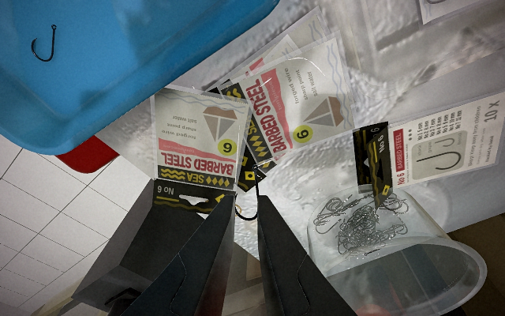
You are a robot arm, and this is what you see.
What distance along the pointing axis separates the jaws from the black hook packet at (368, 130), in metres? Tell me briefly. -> The black hook packet at (368, 130): 0.087 m.
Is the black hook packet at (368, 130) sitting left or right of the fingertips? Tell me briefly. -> Right for the black hook packet at (368, 130).
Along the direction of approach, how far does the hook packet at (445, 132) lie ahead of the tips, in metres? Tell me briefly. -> 0.082 m ahead.
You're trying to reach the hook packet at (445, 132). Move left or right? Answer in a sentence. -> I'm going with right.
